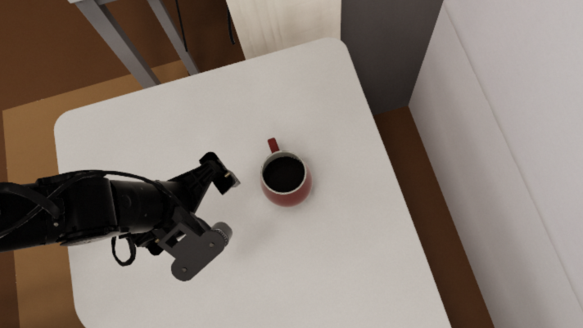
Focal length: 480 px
(1) Camera-wise, the surface at (x=365, y=66) or the red cup located at (x=277, y=186), which is closer?
Solution: The red cup located at (x=277, y=186)
(2) Out of the surface at (x=241, y=56) and the surface at (x=196, y=134), which is closer in?
Solution: The surface at (x=196, y=134)
(3) Does the camera see the surface at (x=300, y=232) from a shorter distance than the surface at (x=219, y=227)? Return a boolean.
Solution: False
(4) Please estimate how far the surface at (x=315, y=56) lies from the red cup located at (x=277, y=186). I need it in inches.
Solution: About 11.4 inches
(5) At what distance from the camera does the surface at (x=315, y=56) appear, in inches?
Solution: About 37.7 inches
(6) Using depth, how far is the surface at (x=219, y=227) from the surface at (x=106, y=157), in inches?
Solution: About 18.9 inches
(7) Taking depth into account, what's the distance between the surface at (x=241, y=56) and the surface at (x=196, y=134), in inches?
Solution: About 38.0 inches
